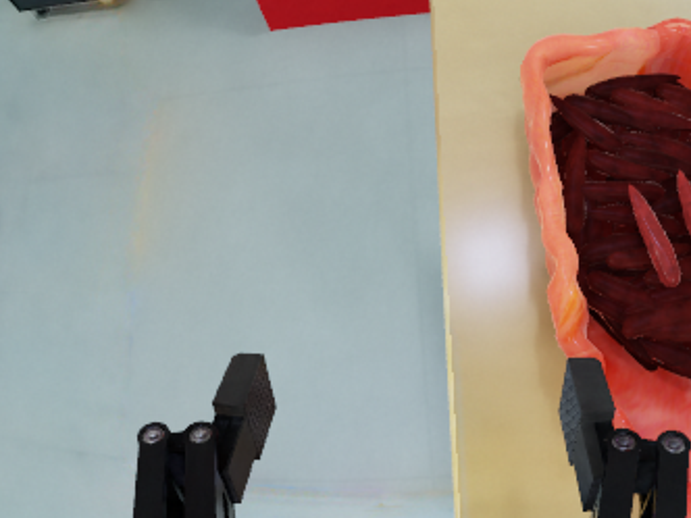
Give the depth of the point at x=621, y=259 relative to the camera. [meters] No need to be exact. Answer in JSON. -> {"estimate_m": 0.24}
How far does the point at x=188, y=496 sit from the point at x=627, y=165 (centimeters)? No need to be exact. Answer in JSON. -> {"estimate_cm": 23}
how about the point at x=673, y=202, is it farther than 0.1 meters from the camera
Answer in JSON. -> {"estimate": true}
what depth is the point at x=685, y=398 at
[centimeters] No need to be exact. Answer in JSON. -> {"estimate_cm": 24}
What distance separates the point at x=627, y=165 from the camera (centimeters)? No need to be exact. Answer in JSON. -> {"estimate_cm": 25}
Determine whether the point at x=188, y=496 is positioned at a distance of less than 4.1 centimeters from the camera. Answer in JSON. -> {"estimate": false}
